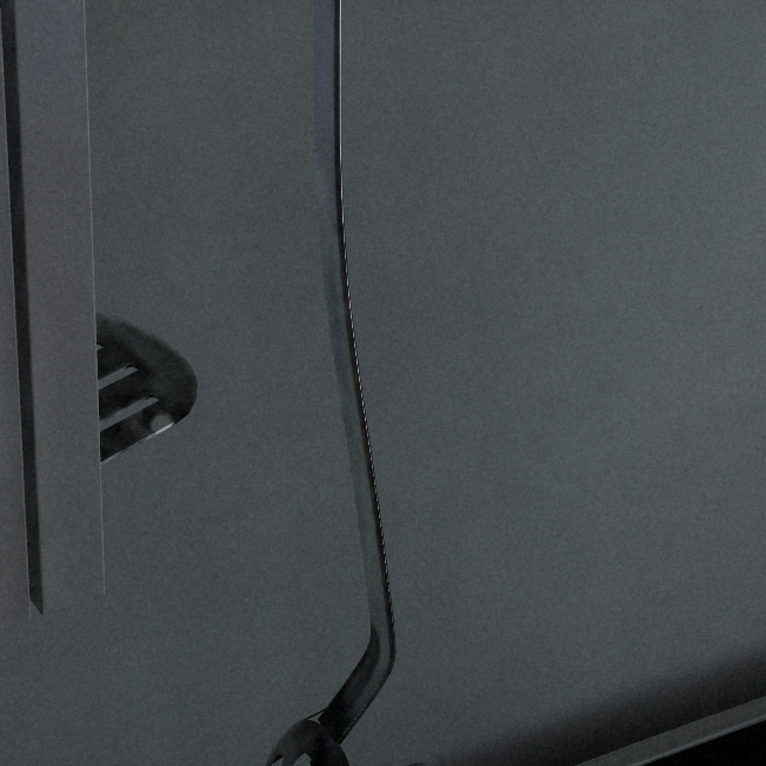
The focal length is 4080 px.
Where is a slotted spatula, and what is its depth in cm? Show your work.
Location: (128, 350)
Edge pixels: (103, 388), (197, 384)
Size in pixels = √((197 - 103)² + (388 - 384)²) = 94 px
True size ≈ 3.0 cm
Distance from the camera = focal length × true size / size in pixels = 4080 × 3.0 / 94 = 130.2 cm
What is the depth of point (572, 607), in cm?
167.7
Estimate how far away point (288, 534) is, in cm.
156.9
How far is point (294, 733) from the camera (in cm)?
117.8
